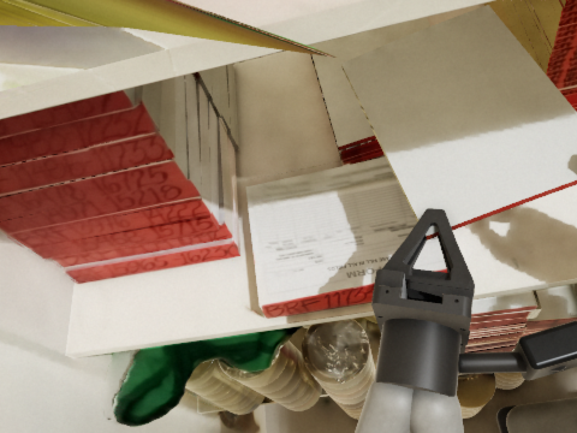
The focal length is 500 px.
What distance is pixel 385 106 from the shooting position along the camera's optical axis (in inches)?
18.83

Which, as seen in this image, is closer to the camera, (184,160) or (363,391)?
(184,160)

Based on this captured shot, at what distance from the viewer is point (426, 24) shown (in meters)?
0.664

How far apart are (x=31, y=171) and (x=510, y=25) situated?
56.6 centimetres

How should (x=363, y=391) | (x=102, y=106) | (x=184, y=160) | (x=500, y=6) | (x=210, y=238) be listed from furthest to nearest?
1. (x=363, y=391)
2. (x=500, y=6)
3. (x=210, y=238)
4. (x=184, y=160)
5. (x=102, y=106)

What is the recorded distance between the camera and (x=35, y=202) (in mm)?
490

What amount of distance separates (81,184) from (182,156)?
9.7 cm

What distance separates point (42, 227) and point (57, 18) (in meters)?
0.378

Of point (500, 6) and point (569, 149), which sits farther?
point (500, 6)

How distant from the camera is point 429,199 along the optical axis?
41.8cm

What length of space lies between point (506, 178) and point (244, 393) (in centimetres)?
59.2

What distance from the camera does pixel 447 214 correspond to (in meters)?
0.407

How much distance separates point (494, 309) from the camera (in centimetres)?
62.4

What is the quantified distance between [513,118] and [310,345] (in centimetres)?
44.6

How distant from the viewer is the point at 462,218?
1.319ft

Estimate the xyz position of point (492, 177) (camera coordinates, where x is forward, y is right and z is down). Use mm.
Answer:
(412, 169, -32)

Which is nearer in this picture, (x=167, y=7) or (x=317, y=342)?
(x=167, y=7)

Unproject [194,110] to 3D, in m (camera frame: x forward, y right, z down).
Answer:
(0.551, -0.104, -0.117)

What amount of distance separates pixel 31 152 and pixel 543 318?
2.235 feet

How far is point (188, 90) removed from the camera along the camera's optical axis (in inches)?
21.37

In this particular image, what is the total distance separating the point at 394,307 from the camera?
0.337 meters

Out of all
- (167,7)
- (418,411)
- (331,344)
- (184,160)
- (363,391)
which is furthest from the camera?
(363,391)

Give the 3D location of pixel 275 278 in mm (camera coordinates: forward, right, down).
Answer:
(550, -14, 68)
